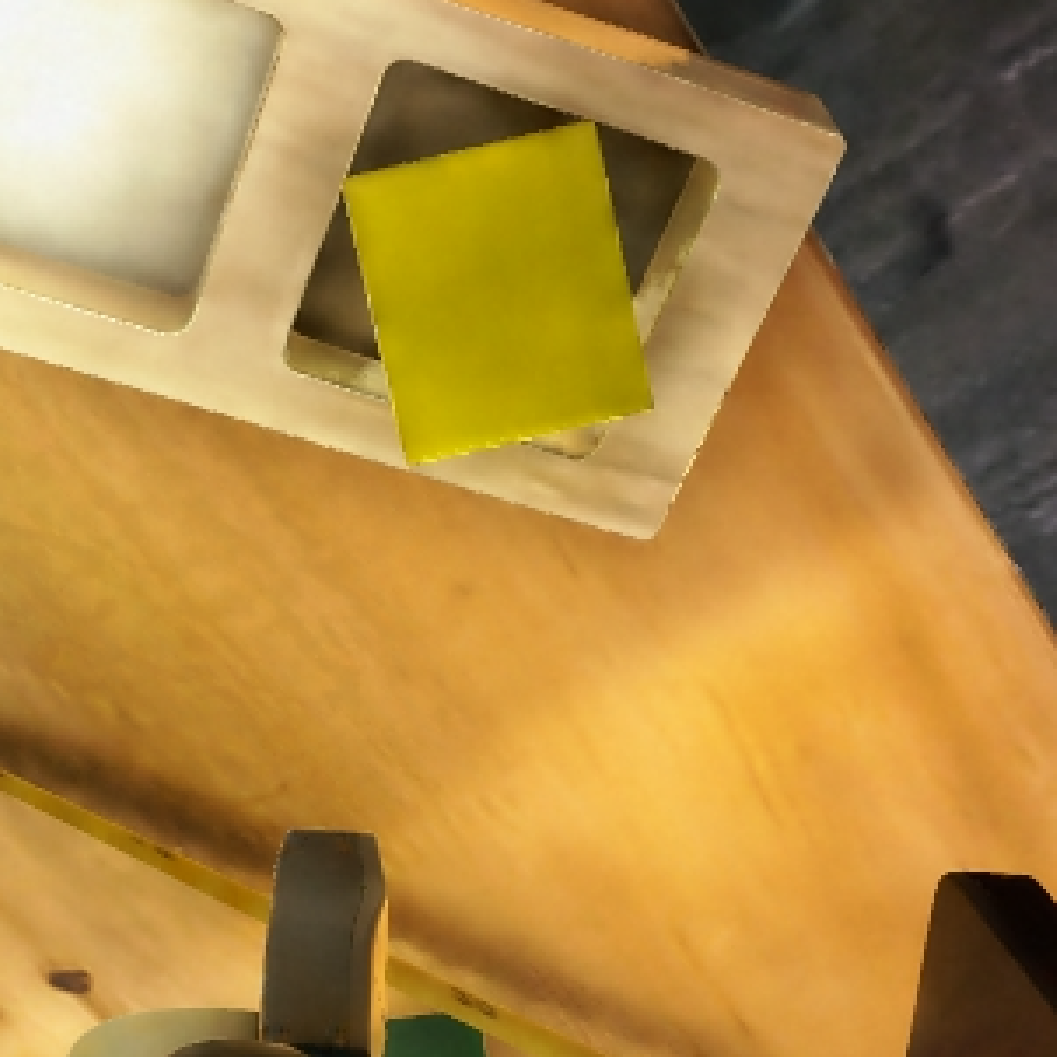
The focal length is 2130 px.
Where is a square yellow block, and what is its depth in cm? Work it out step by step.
Pixel: (526, 225)
Edges: (467, 150), (531, 436)
Apparent size = sqrt((531 - 467)^2 + (436 - 150)^2) = 293 px
Actual size: about 3.2 cm
Distance = focal length * actual size / apparent size = 2130 * 3.2 / 293 = 23.3 cm
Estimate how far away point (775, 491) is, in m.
0.27
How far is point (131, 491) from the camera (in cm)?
27.2
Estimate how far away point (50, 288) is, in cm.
24.6
